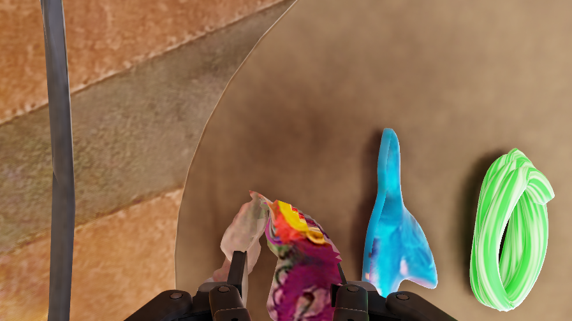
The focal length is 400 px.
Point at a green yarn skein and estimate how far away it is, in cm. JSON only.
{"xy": [506, 286], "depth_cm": 24.1}
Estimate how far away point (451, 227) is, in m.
0.26
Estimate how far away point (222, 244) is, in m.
0.21
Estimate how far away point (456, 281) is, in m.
0.27
